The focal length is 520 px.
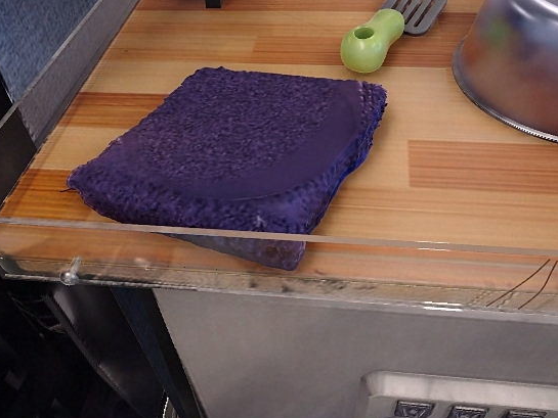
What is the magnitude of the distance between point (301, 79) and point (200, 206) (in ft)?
0.298

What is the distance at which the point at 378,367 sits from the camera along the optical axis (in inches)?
11.13

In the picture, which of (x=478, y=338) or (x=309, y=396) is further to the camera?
(x=309, y=396)

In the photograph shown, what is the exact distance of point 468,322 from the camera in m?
0.238

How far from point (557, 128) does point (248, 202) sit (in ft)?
0.468

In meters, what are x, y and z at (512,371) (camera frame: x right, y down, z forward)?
(0.121, 0.084, 0.267)

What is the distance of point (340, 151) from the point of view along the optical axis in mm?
207

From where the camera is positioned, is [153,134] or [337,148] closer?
[337,148]

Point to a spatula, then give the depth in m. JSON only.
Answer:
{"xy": [367, 54], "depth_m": 0.260}

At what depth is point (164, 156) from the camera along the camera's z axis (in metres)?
0.217

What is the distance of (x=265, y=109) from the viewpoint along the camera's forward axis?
0.233 m

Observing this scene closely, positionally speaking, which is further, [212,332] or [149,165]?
[212,332]

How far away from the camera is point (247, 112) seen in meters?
0.232

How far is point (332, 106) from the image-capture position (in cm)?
22.9

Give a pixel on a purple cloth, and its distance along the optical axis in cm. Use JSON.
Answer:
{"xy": [267, 171], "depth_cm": 20.4}

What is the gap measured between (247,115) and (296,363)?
0.472 ft

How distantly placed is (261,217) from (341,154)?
0.148 feet

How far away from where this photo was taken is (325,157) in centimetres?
20.6

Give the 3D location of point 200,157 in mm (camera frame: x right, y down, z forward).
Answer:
(-32, -21, 214)
